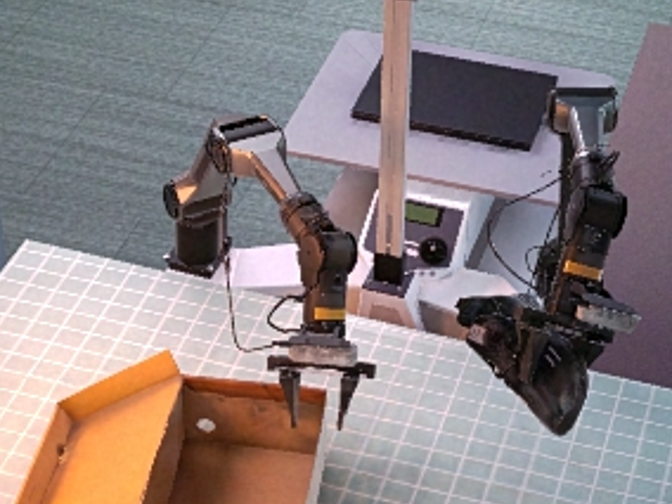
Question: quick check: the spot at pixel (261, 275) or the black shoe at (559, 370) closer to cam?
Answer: The black shoe at (559, 370).

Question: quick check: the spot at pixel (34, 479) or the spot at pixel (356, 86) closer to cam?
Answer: The spot at pixel (34, 479).

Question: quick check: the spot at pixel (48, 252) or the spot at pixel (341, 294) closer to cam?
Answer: The spot at pixel (341, 294).

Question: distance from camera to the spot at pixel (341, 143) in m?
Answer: 3.0 m.

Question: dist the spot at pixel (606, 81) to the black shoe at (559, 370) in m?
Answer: 1.1 m.

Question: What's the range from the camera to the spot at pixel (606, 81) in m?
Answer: 3.2 m.

